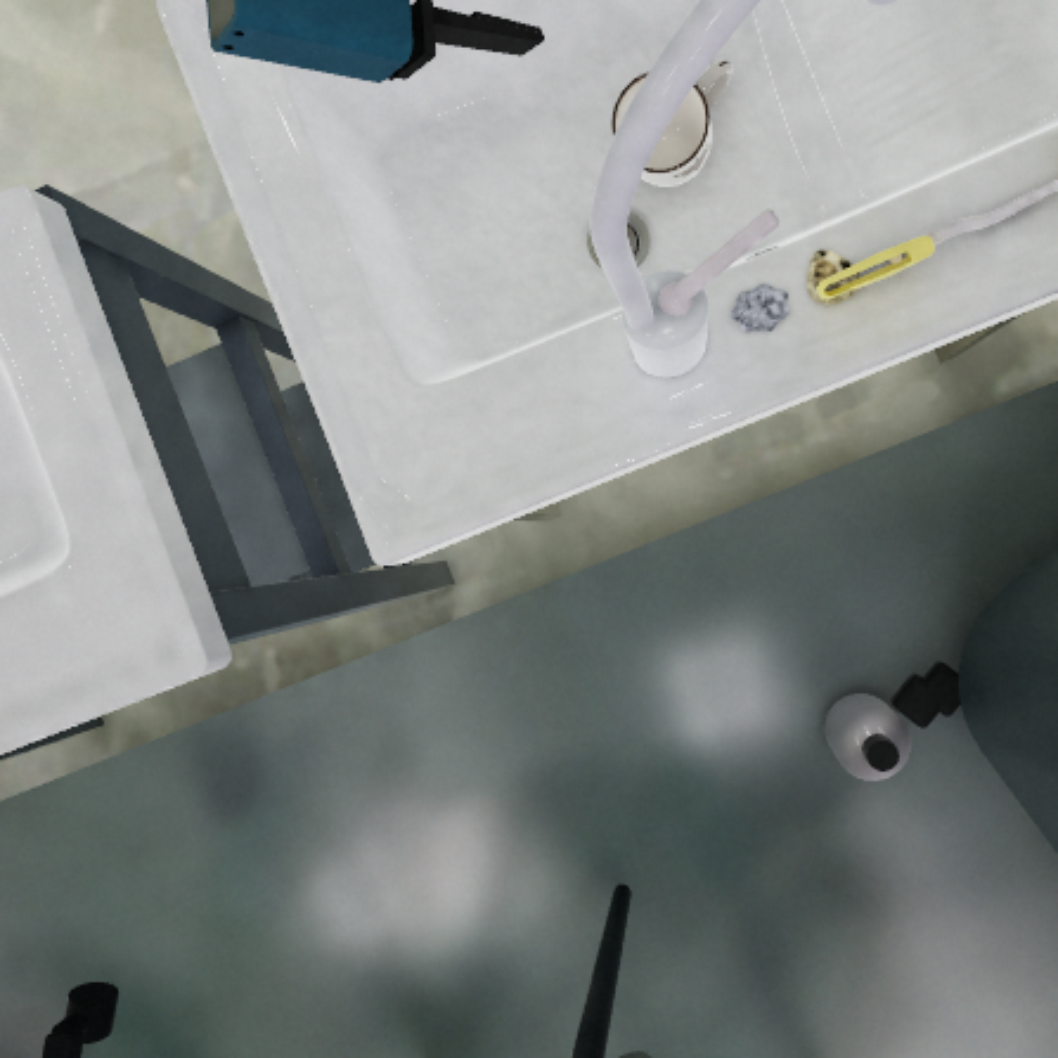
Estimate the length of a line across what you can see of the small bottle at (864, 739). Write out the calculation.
True size ≈ 8.5 cm
Opposite edges: (840, 764), (894, 710)
Size in the image = sqrt((894 - 840)^2 + (764 - 710)^2) = 76 px
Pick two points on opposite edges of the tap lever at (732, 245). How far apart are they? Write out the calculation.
True size ≈ 8.5 cm
Opposite edges: (662, 310), (771, 210)
Size in the image = sqrt((771 - 662)^2 + (310 - 210)^2) = 148 px
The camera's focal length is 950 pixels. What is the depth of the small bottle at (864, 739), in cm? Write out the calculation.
Distance from the camera = focal length * true size / size in the image = 950 * 8.5 / 76 = 106.2 cm
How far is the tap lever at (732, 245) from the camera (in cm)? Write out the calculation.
Distance from the camera = focal length * true size / size in the image = 950 * 8.5 / 148 = 54.6 cm
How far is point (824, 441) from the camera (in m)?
1.446
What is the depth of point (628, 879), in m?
1.179
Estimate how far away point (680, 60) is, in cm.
34.6
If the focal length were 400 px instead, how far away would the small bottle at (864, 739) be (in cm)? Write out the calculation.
Distance from the camera = focal length * true size / size in the image = 400 * 8.5 / 76 = 44.7 cm
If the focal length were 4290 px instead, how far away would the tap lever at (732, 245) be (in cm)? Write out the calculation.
Distance from the camera = focal length * true size / size in the image = 4290 * 8.5 / 148 = 246.4 cm
